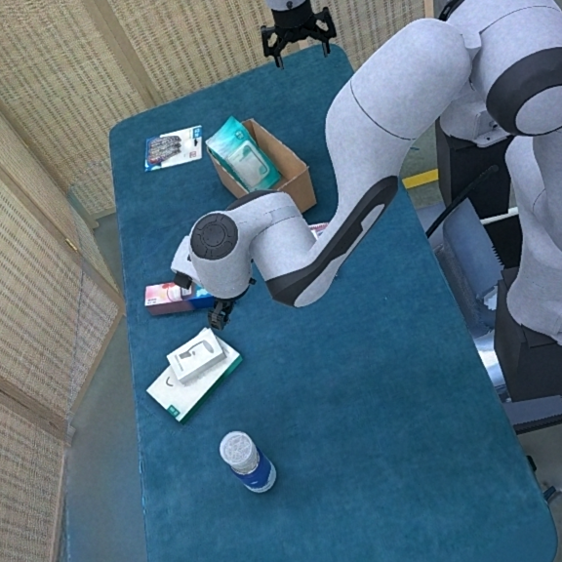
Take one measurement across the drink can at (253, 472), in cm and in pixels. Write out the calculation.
Actual size: about 6.5 cm
Edges: (242, 482), (269, 460)
Apparent size = sqrt((269 - 242)^2 + (482 - 460)^2) = 35 px
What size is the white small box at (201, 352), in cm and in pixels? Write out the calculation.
Actual size: about 11.3 cm
Edges: (173, 370), (219, 342)
Apparent size = sqrt((219 - 173)^2 + (370 - 342)^2) = 54 px
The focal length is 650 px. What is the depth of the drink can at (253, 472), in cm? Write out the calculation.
Depth = focal length * actual size / apparent size = 650 * 6.5 / 35 = 120.7 cm
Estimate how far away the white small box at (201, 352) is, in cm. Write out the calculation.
Depth = focal length * actual size / apparent size = 650 * 11.3 / 54 = 136.0 cm
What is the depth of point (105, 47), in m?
2.107
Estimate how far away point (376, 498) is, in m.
1.165
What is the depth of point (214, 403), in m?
1.368
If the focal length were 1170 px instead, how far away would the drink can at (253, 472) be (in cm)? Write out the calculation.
Depth = focal length * actual size / apparent size = 1170 * 6.5 / 35 = 217.3 cm
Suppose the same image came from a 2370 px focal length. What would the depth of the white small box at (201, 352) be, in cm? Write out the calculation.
Depth = focal length * actual size / apparent size = 2370 * 11.3 / 54 = 495.9 cm
